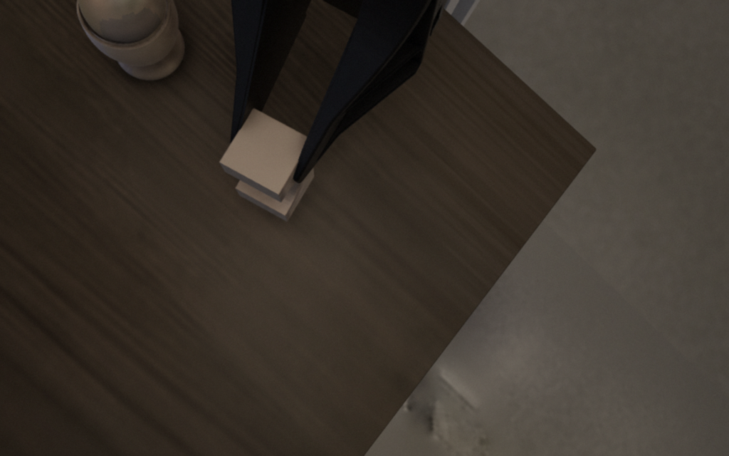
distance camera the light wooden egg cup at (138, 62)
319mm
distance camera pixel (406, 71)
271mm
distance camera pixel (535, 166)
384mm
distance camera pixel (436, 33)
383mm
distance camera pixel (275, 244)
361mm
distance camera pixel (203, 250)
355mm
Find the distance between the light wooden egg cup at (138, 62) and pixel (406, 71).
149mm
